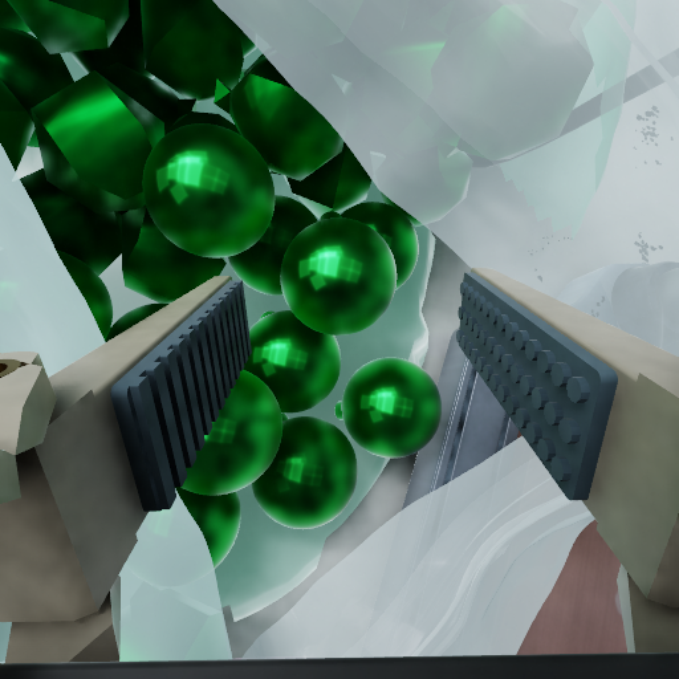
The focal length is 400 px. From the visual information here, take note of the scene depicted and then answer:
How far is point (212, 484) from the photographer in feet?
0.351

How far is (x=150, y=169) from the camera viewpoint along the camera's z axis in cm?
10.7

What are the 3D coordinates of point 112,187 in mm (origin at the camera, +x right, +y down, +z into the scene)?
(-67, -45, 116)

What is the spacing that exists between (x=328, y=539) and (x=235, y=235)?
12.2 centimetres

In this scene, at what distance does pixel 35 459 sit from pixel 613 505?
0.061m

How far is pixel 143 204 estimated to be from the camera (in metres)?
0.134

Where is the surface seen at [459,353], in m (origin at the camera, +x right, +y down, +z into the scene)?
(0.051, 0.006, 0.169)

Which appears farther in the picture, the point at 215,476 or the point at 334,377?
the point at 334,377

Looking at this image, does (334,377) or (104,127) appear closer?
(104,127)

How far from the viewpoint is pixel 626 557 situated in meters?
0.044

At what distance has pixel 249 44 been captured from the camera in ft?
0.554

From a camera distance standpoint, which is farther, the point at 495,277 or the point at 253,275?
the point at 253,275

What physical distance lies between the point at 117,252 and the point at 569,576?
0.198 meters

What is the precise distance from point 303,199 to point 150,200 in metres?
0.066

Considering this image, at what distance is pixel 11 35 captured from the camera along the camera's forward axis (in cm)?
12.9

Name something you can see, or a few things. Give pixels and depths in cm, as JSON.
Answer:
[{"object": "green bauble", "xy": [328, 292], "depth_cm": 11.4}]

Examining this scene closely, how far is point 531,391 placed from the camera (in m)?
0.061

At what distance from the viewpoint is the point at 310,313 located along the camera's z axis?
120 millimetres
